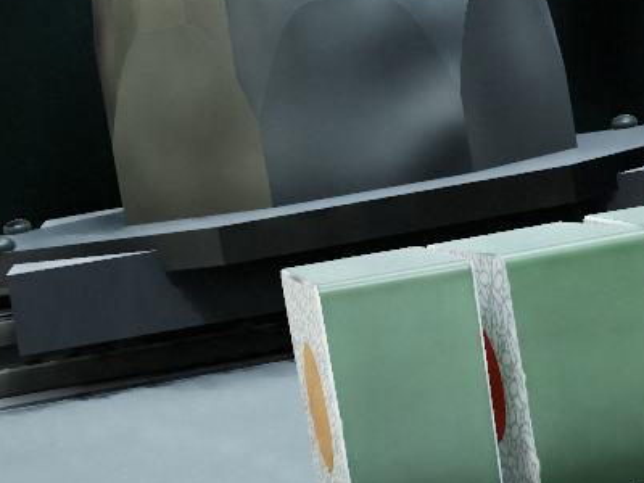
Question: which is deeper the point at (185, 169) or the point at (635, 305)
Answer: The point at (185, 169)

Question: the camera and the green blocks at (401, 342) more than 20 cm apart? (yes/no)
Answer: Yes

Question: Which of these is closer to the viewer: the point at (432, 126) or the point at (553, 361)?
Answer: The point at (553, 361)

